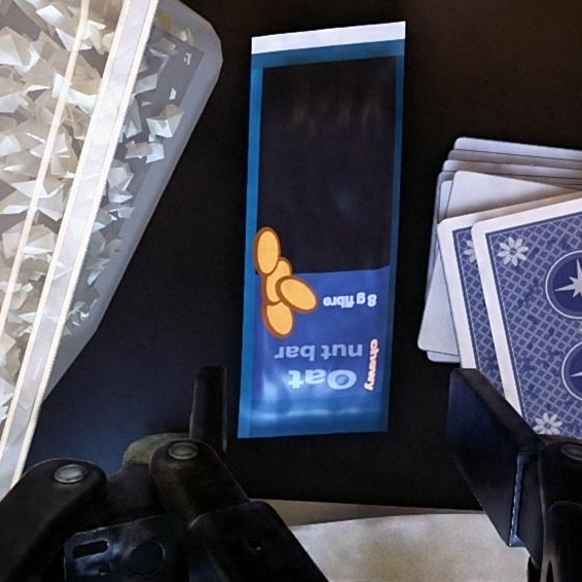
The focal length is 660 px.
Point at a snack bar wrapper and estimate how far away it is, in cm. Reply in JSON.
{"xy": [294, 338], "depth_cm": 21.9}
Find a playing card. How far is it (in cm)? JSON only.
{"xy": [468, 312], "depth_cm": 22.2}
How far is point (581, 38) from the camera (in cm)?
21.3
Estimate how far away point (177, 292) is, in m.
0.236
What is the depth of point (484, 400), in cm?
14.0
